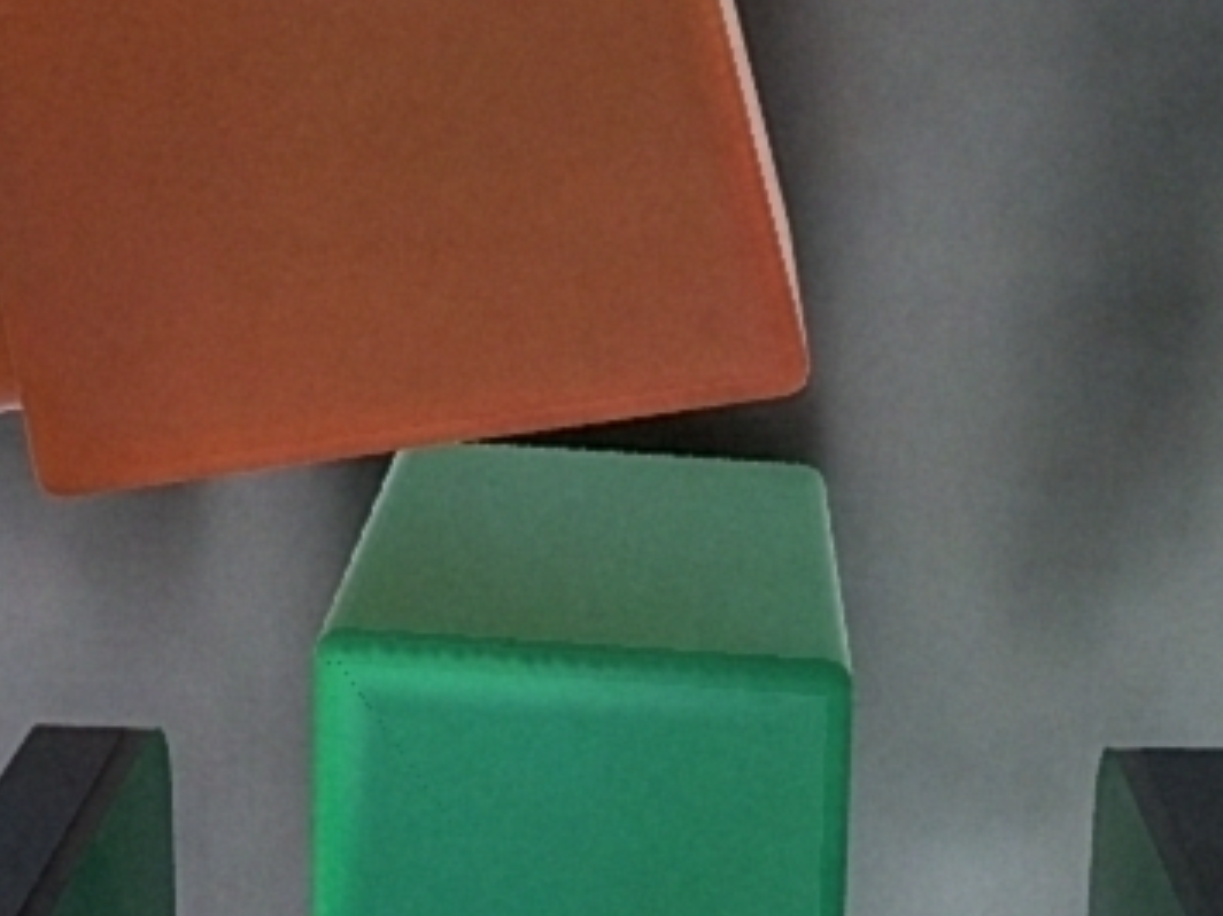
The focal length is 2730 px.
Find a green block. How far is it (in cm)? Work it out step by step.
Pixel: (666, 645)
Endpoints: (313, 877), (847, 897)
Size in the image = sqrt((847 - 313)^2 + (897 - 877)^2) = 534 px
True size ≈ 2.7 cm
Distance = focal length * true size / size in the image = 2730 * 2.7 / 534 = 13.8 cm
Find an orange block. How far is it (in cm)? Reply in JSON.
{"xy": [194, 160], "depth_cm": 13.1}
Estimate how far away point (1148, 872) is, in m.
0.136
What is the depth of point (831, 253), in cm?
17.2
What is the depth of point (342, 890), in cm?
14.1
